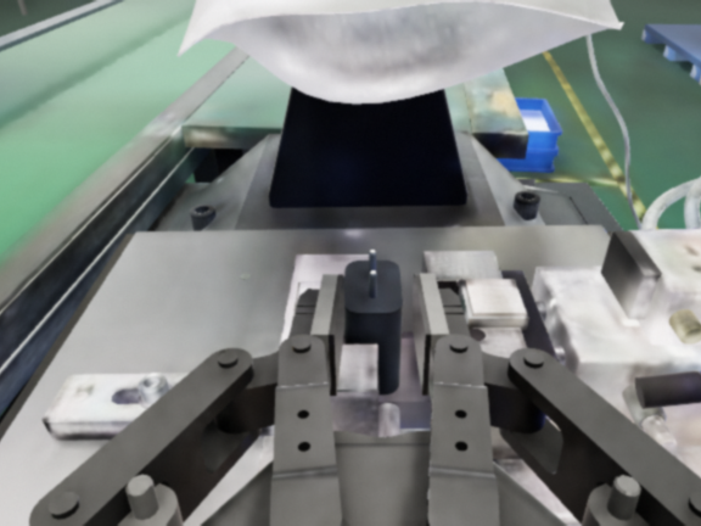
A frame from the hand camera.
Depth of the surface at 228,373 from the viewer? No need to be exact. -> 0.14 metres
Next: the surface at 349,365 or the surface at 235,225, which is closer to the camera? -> the surface at 349,365
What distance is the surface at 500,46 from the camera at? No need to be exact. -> 0.11 metres
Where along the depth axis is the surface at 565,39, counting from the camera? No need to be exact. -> 0.11 metres
